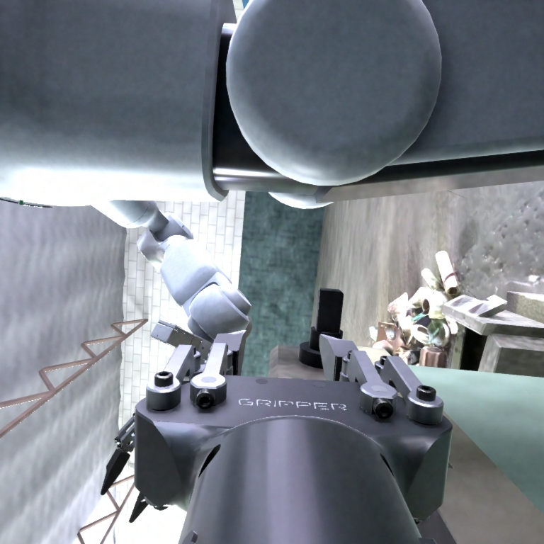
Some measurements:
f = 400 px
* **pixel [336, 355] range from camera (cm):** 17.3
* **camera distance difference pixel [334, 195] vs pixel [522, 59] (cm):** 10.5
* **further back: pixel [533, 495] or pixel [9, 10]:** pixel [533, 495]
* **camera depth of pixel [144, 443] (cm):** 11.0
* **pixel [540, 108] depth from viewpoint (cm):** 27.9
